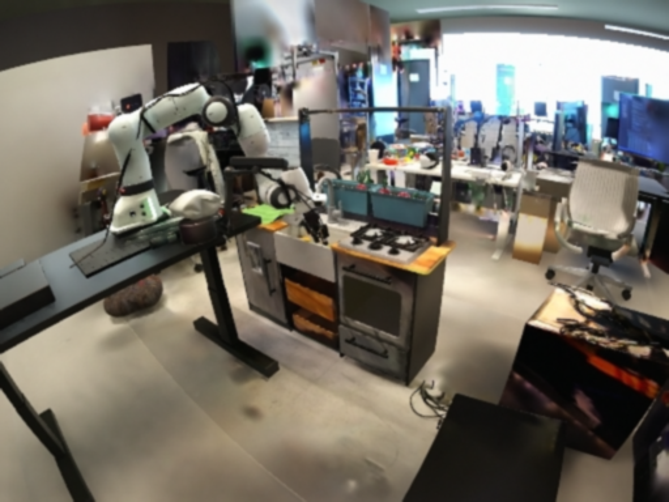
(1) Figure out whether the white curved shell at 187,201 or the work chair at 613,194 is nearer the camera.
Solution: Going with the white curved shell.
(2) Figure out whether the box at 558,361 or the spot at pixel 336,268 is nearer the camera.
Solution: Going with the box at 558,361.
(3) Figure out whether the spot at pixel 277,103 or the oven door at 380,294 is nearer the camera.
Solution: Going with the oven door at 380,294.
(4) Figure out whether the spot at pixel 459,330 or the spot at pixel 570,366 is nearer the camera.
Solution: Going with the spot at pixel 570,366.
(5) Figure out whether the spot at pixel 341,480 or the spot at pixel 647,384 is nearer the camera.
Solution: Going with the spot at pixel 647,384.
